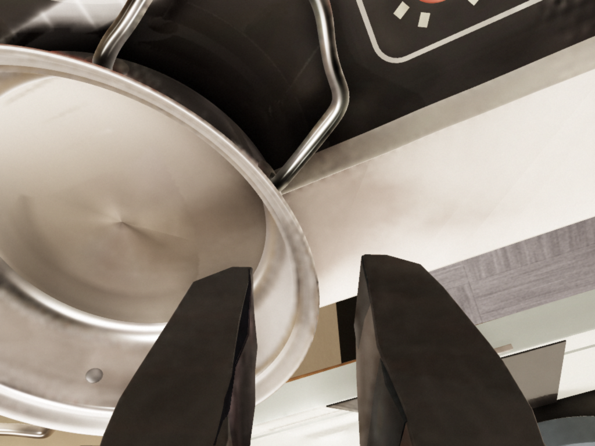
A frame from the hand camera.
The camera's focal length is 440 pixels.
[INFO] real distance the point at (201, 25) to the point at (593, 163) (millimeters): 97
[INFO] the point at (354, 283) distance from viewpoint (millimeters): 130
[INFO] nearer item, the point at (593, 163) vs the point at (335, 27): point at (335, 27)
